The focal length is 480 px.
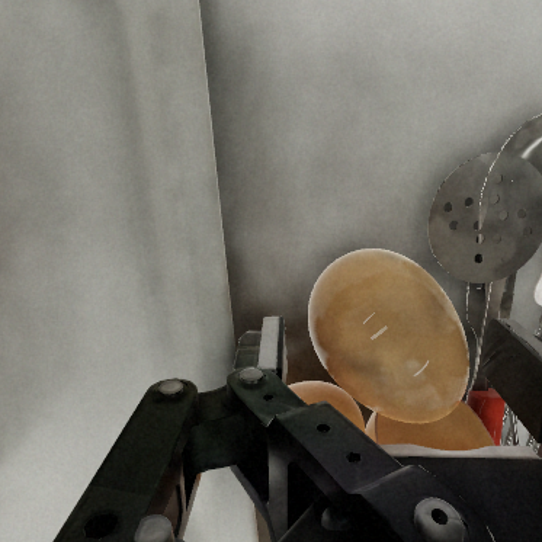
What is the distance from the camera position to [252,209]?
162 millimetres

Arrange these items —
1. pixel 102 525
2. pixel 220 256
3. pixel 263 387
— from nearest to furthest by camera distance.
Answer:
pixel 102 525
pixel 263 387
pixel 220 256

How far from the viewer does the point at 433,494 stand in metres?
0.071

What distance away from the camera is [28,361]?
0.525 feet

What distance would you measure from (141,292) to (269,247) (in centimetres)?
4.6

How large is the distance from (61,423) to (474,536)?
14.5 cm

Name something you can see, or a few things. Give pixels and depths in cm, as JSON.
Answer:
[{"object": "toy eggshell", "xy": [361, 313], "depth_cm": 13.6}, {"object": "skimmer", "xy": [515, 182], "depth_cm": 16.6}, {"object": "metal utensil", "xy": [475, 313], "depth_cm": 18.3}]

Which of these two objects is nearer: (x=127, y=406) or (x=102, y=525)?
(x=102, y=525)

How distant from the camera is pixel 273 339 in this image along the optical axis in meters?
0.139

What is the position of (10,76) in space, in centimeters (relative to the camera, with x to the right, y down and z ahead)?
(-7.4, -5.6, 13.5)

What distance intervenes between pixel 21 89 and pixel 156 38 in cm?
4.9

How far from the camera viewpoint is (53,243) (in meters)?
0.150

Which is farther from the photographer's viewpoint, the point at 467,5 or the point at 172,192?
the point at 467,5

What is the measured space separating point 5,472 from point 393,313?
5.70 inches

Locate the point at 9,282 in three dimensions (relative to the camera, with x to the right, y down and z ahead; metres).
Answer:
(-0.083, 0.003, 0.152)

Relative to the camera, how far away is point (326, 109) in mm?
156

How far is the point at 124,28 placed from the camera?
0.437 feet

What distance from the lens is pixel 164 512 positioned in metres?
0.088
